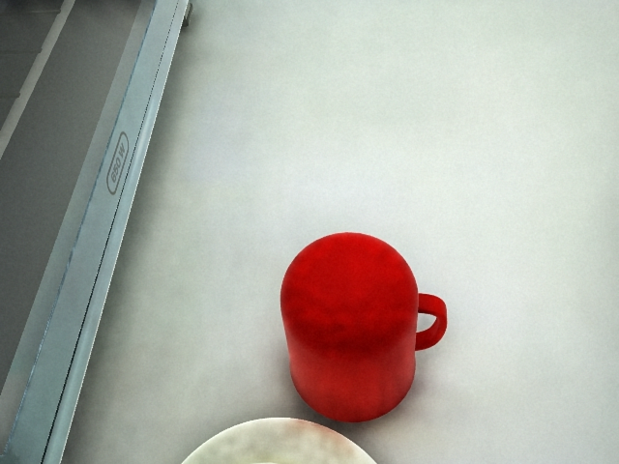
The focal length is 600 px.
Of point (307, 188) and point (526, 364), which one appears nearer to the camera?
point (526, 364)

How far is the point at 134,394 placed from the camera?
8.34 inches

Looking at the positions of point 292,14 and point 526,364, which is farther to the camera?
point 292,14

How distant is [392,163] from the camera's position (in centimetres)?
26.8

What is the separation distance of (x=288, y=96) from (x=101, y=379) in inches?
6.36

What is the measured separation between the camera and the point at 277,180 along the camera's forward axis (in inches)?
10.54

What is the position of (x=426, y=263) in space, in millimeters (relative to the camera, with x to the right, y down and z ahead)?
(46, 12, 236)

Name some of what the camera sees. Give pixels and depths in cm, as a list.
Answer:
- red toy cup (338, 279): 16.5 cm

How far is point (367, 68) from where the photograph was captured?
30.9 centimetres

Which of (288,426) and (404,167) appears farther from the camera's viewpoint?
(404,167)

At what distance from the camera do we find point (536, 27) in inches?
12.56

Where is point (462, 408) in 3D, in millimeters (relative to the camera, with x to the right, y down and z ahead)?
(51, 59, 200)

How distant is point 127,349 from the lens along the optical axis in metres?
0.223

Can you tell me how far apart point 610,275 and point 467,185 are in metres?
0.066

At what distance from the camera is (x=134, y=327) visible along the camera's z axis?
0.749ft

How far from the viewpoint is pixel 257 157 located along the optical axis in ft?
0.910

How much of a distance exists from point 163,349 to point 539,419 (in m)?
0.133
